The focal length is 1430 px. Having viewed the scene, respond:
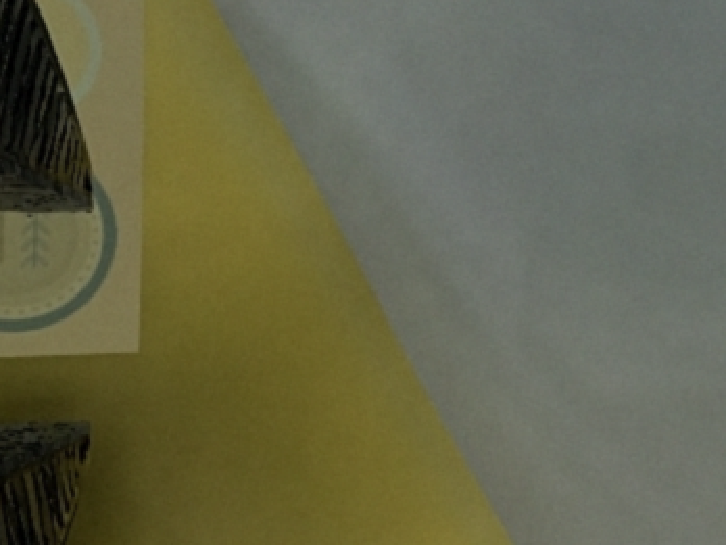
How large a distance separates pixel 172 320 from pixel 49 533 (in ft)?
0.174

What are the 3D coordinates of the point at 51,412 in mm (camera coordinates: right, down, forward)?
(-45, 20, 218)

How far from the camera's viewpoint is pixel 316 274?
0.765 feet

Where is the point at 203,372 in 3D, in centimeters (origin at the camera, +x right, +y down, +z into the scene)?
(-2.4, 1.5, 22.6)

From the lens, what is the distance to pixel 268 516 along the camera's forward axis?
0.229 m

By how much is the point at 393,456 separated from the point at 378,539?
1.3cm

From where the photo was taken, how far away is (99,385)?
22.1cm

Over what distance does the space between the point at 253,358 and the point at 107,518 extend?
0.104 feet

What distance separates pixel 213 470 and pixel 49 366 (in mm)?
30

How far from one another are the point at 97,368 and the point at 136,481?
0.018 meters

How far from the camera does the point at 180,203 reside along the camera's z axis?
0.226m

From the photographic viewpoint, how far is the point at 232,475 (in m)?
0.227

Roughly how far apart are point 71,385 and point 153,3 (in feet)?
0.195

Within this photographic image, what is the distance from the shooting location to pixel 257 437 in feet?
0.752

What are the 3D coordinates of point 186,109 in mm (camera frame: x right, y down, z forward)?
(-27, -26, 226)

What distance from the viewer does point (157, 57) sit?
0.225 m

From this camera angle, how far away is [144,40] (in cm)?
22.4

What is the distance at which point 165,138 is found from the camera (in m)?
0.225
